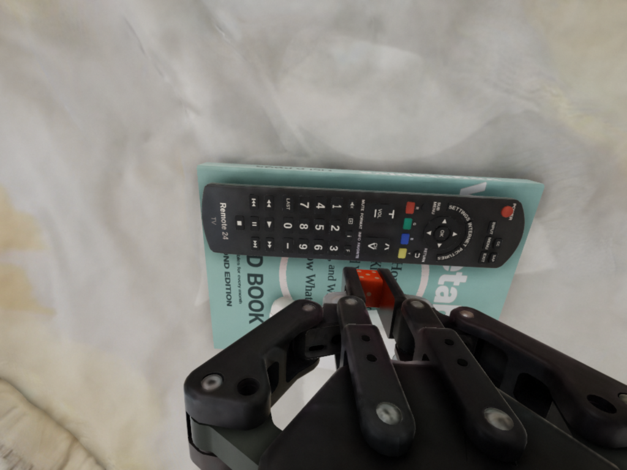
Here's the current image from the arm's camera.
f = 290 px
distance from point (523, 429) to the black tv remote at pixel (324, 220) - 0.141 m
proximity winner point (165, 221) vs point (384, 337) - point (384, 337)
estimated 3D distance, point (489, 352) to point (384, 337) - 0.098 m
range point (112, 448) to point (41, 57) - 0.372 m
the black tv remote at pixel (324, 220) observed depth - 0.188 m
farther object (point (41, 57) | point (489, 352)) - point (41, 57)
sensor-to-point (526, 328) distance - 0.271 m
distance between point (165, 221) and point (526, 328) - 0.344 m
